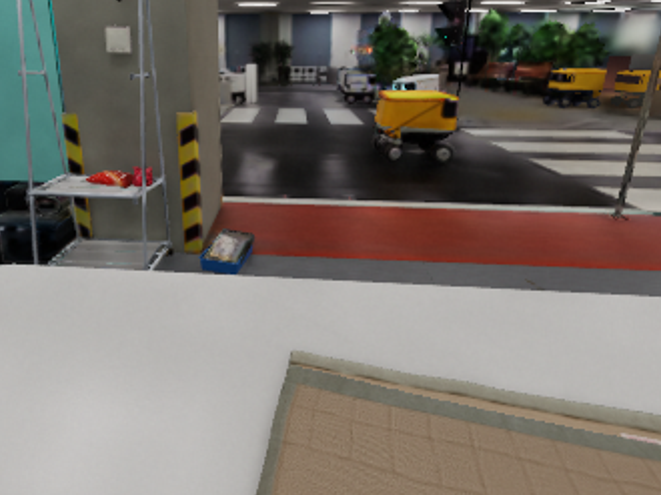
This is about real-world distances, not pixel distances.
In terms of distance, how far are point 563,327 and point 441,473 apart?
262 mm

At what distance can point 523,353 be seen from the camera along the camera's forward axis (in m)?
0.471

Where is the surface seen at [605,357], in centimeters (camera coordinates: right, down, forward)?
(25.0, 9.1, 48.2)

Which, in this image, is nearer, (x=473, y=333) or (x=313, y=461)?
(x=313, y=461)

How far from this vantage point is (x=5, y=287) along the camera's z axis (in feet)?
1.473

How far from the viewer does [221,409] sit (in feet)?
1.168

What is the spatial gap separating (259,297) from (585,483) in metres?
0.313

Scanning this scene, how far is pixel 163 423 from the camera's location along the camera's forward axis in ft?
1.101

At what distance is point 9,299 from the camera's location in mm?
432

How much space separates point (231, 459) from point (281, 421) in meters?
0.045

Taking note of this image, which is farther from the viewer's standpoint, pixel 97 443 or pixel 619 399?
pixel 619 399

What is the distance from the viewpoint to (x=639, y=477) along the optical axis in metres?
0.359

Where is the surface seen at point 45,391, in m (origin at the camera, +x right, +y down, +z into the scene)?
(-0.259, 0.122, 0.340)

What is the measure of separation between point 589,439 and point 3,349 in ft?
1.692

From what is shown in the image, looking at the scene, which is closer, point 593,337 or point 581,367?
point 581,367

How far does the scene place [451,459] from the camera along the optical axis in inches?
13.53

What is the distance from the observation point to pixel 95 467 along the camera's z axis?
297mm
